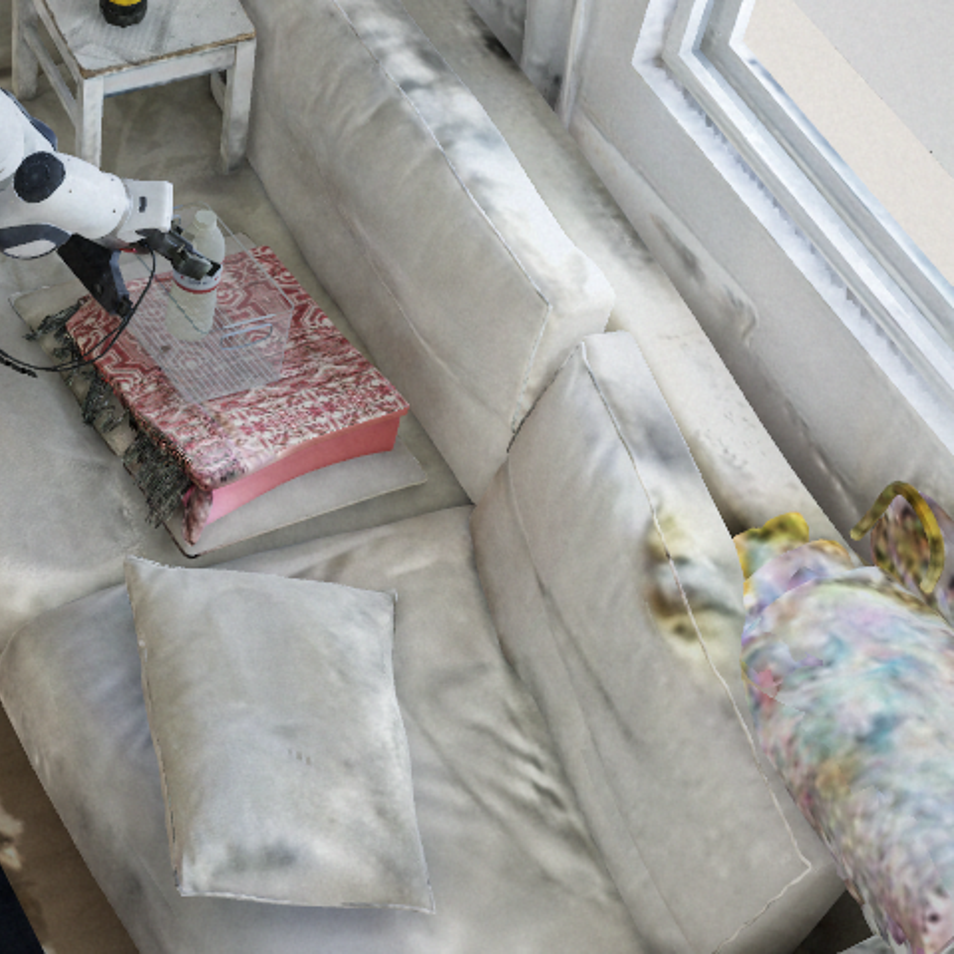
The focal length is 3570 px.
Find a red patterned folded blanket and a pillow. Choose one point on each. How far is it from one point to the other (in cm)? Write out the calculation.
Red patterned folded blanket: at (239, 456), depth ≈ 466.1 cm
Pillow: at (299, 788), depth ≈ 429.8 cm
Gap in the image plane ≈ 40.7 cm
Depth gap = 466.1 − 429.8 = 36.3 cm
Straight-line distance = √(gap in the image plane² + depth gap²) = √(40.7² + 36.3²) = 54.5 cm
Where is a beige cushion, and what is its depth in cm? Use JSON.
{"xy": [307, 491], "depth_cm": 475.8}
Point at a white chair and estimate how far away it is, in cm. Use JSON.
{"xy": [120, 56], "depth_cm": 496.8}
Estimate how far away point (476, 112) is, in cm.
485.0
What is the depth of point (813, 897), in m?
4.28
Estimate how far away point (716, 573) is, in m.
4.45
